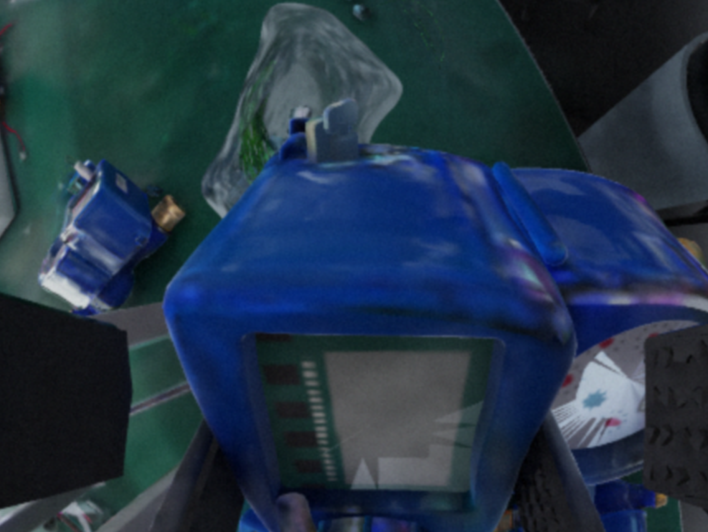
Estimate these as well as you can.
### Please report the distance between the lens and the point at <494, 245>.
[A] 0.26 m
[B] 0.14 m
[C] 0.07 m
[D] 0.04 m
[C]

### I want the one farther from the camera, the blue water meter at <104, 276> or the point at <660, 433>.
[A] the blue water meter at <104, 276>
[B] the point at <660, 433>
[A]

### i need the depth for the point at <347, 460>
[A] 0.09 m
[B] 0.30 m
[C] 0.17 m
[A]

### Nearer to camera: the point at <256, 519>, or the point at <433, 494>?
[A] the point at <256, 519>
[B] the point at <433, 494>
[B]

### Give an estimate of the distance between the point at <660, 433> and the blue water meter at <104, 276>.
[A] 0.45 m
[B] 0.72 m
[A]

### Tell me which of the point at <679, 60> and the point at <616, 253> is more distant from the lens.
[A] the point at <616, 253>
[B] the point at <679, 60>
[B]

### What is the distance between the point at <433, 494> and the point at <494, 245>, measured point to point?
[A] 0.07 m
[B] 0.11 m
[A]

